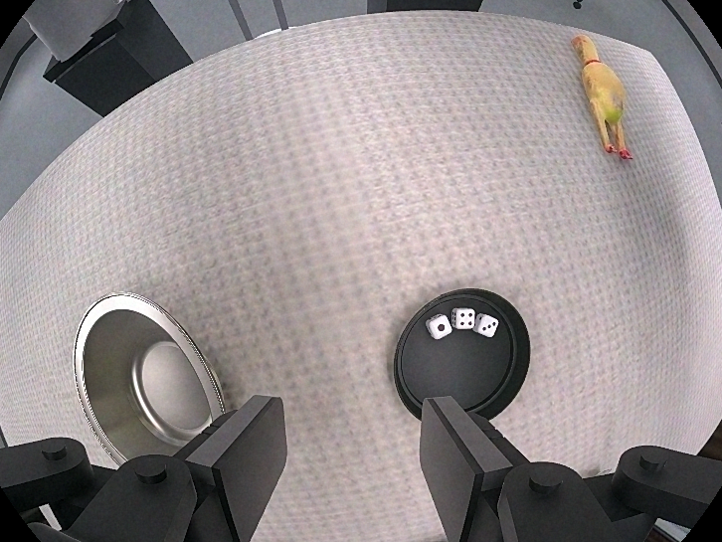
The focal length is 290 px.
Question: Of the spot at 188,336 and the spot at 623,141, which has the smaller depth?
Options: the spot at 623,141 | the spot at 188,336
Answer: the spot at 188,336

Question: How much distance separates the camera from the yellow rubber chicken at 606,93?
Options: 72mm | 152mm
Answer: 152mm

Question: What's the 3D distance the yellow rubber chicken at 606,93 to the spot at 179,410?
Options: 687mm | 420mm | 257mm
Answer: 420mm

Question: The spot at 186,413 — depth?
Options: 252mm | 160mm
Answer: 160mm

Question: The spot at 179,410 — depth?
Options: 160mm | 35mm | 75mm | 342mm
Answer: 160mm

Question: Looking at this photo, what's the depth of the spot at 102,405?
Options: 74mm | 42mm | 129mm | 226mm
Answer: 129mm

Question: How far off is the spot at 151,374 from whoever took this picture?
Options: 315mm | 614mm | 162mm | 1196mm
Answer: 162mm

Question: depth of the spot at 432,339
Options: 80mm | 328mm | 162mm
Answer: 162mm

